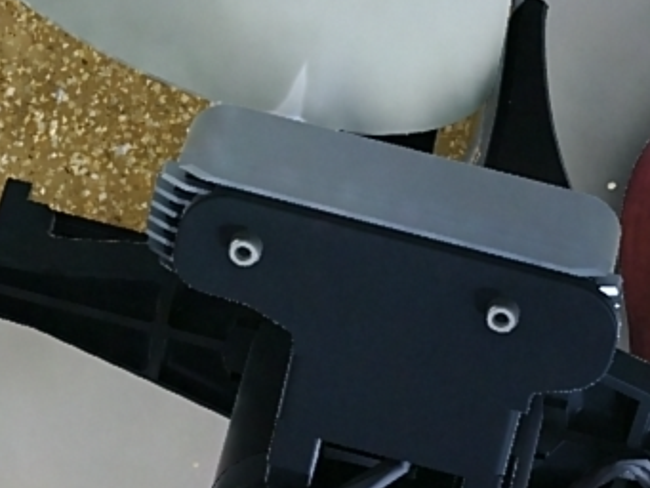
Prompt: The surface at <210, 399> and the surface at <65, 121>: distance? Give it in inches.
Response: They're about 4.1 inches apart.

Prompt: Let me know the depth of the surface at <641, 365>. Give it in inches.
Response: I'd estimate 34.1 inches.

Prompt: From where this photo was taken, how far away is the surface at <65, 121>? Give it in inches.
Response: I'd say 38.5 inches.

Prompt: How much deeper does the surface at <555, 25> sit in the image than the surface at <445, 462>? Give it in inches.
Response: About 8.9 inches further away.

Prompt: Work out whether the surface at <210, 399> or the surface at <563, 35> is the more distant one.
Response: The surface at <563, 35> sits farther back.

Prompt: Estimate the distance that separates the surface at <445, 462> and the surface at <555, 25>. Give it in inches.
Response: Best guess: 9.6 inches.

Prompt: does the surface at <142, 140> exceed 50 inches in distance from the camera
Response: No

